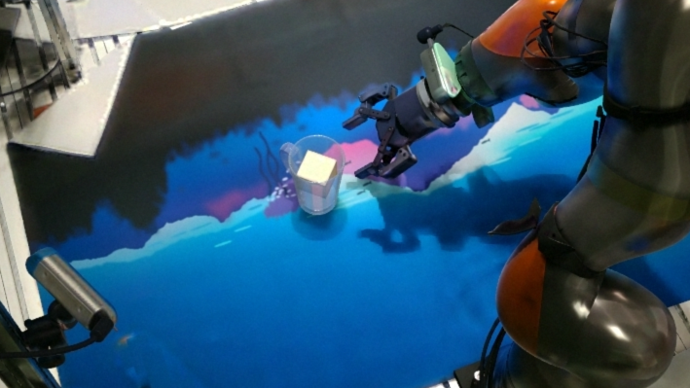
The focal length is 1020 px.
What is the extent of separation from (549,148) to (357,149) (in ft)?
1.11

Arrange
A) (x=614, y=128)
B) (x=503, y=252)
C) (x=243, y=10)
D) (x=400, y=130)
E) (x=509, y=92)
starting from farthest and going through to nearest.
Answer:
(x=243, y=10) > (x=503, y=252) > (x=400, y=130) > (x=509, y=92) > (x=614, y=128)

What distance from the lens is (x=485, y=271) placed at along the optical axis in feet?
5.50

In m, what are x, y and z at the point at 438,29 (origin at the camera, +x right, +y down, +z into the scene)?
(0.137, -0.241, 1.499)

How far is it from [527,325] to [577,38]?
35.2 cm

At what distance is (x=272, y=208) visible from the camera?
1.73 metres

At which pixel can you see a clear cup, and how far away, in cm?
[321,198], 166.4 cm

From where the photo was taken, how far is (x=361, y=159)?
5.839ft

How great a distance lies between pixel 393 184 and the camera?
1.76 meters

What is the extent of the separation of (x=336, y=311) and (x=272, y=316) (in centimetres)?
10.1

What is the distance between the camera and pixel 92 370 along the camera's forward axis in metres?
1.59

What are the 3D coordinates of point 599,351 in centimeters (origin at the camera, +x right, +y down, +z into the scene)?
(29.9, 18.5, 119.5)

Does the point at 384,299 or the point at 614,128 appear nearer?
the point at 614,128

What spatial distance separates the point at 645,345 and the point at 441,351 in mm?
473

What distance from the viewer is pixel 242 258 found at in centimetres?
168.4

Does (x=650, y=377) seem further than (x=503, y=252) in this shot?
No

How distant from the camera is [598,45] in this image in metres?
1.21

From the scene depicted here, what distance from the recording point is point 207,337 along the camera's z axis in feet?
5.30
